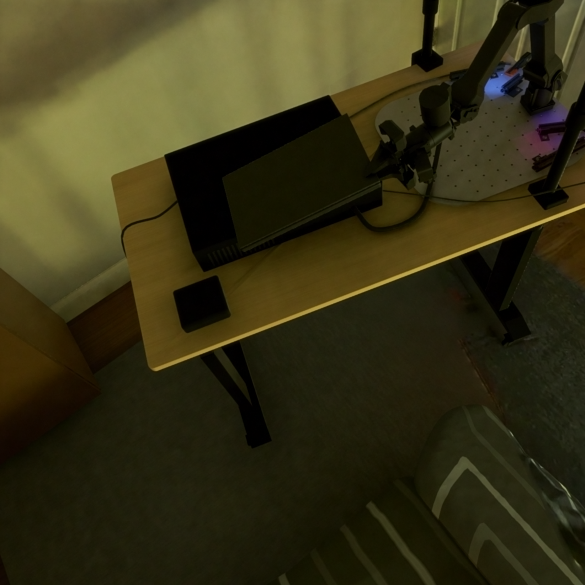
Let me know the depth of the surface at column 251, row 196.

118 cm.

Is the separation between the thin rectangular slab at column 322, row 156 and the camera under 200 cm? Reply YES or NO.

YES.

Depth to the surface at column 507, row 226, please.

118 cm.

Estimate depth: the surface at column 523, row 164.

125 cm.

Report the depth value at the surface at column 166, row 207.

138 cm.

